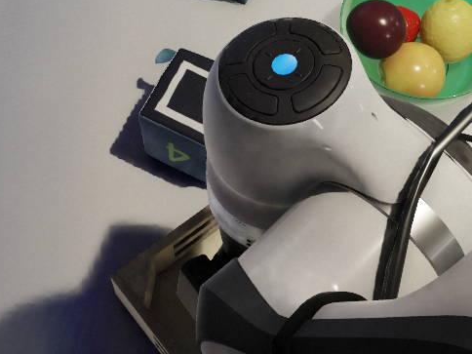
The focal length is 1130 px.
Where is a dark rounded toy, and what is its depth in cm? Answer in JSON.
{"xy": [385, 30], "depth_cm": 98.9}
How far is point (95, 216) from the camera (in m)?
1.037
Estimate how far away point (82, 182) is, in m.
1.053
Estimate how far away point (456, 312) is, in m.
0.435
